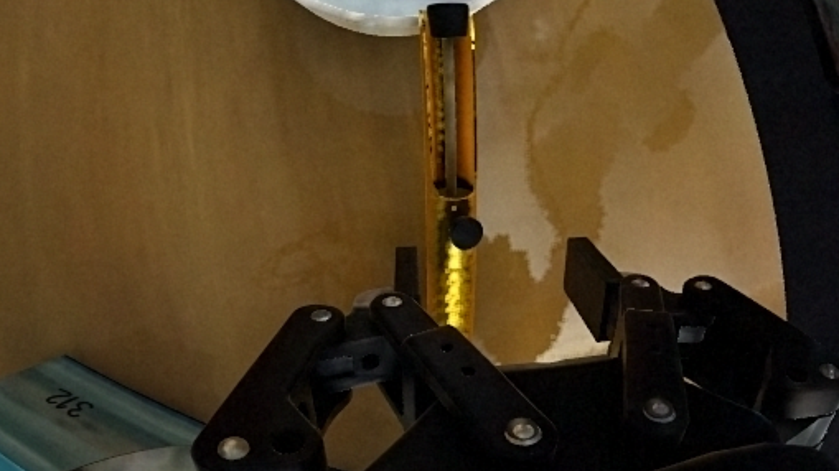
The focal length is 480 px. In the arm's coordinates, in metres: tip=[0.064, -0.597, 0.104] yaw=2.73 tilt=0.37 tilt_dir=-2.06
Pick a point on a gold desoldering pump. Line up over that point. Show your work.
Gold desoldering pump: at (450, 104)
Where the gripper would land: (469, 255)
Offset right in the picture ≈ -0.014 m
Offset up in the picture ≈ 0.055 m
Picture right, in the arm's axes = (cos(yaw), sin(yaw)) = (cos(2.73), sin(2.73)) = (-0.916, 0.400)
Picture up, in the arm's axes = (-sin(yaw), cos(yaw)) = (-0.400, -0.916)
Move = offset right × picture right + offset up × picture up = -0.014 × (-0.916, 0.400) + 0.055 × (-0.400, -0.916) = (-0.009, -0.056) m
Goal = tip + move = (0.064, -0.597) + (-0.009, -0.056) = (0.055, -0.653) m
Length of the move = √((-0.009)² + (-0.056)²) = 0.057 m
Lined up before the move (within 0.02 m)? 0.057 ≥ 0.02, so no
